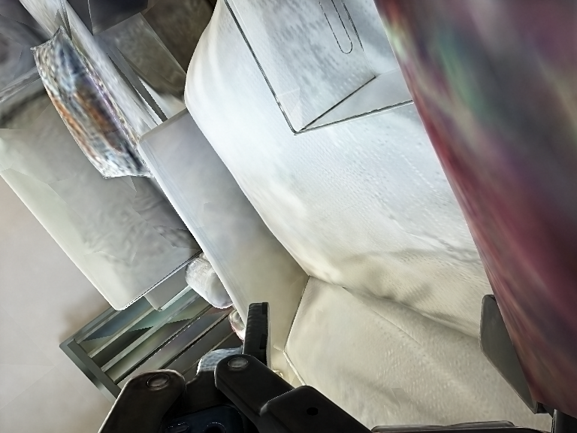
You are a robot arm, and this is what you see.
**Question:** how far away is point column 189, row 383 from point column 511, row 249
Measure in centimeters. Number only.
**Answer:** 9.0

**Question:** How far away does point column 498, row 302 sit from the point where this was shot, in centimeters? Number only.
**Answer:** 6.5

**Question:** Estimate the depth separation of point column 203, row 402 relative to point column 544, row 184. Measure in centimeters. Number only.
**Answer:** 6.5

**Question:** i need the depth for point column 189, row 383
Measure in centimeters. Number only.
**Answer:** 11.5

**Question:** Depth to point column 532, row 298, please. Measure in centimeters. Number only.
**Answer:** 5.2

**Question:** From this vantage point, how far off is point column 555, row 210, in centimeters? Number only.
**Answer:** 4.2

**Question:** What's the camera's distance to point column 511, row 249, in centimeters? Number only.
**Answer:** 5.1

